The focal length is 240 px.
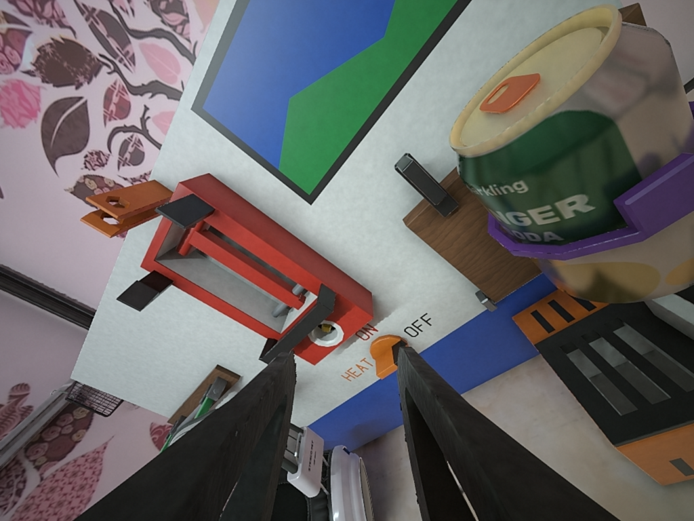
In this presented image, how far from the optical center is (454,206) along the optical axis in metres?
0.153

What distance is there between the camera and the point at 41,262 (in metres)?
0.549

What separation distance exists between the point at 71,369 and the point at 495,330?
2.763ft

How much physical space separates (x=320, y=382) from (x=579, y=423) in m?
0.250

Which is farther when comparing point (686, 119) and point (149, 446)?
point (149, 446)

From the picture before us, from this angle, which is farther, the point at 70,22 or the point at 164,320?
the point at 70,22

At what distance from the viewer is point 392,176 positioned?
175 millimetres

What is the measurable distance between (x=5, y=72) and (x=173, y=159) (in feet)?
1.619

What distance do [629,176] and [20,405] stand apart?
0.875 metres

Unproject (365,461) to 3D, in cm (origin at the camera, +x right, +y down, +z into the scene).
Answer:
(2.7, 29.5, 35.2)

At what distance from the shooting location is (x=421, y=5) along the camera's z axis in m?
0.131

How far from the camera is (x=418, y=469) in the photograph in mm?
66

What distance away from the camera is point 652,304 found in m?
0.143

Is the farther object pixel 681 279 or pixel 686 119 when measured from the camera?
pixel 681 279

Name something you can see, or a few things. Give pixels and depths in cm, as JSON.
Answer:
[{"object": "grating", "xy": [650, 317], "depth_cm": 15.5}, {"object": "black wire basket", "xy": [91, 410], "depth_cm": 49.2}]

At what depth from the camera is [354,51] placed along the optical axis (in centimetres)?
14.2

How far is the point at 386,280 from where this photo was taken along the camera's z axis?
0.721ft

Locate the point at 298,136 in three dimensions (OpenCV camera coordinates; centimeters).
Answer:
(-3.3, -8.6, 16.5)
